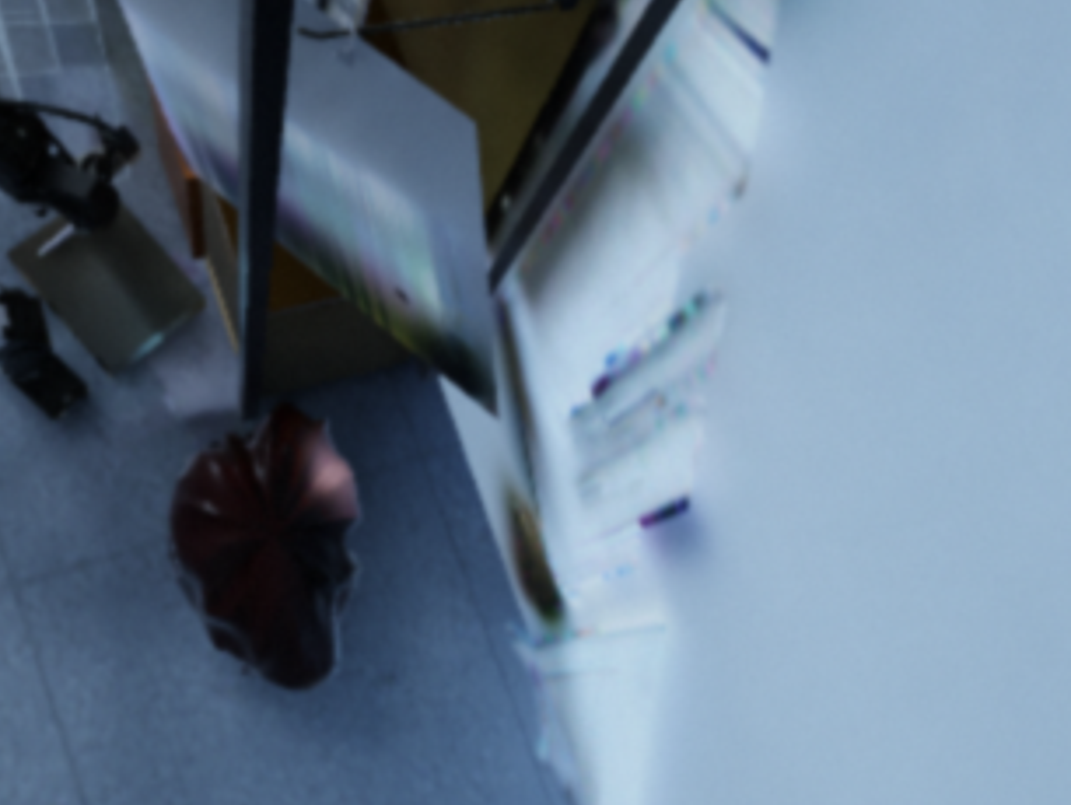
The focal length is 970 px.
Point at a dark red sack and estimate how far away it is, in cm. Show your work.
Position in the image: (271, 607)
Endpoints: (262, 420), (262, 681)
Size in pixels = 681 - 420 = 261 px
Real size ≈ 34.0 cm
Distance = focal length · real size / size in pixels = 970 · 34.0 / 261 = 126.4 cm
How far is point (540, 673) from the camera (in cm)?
151.6
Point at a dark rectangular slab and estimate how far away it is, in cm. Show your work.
Position in the image: (124, 295)
Endpoints: (59, 320), (153, 239)
Size in pixels = √((153 - 59)² + (320 - 239)²) = 124 px
Real size ≈ 18.1 cm
Distance = focal length · real size / size in pixels = 970 · 18.1 / 124 = 141.6 cm
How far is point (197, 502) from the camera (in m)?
1.200
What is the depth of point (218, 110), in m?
0.848
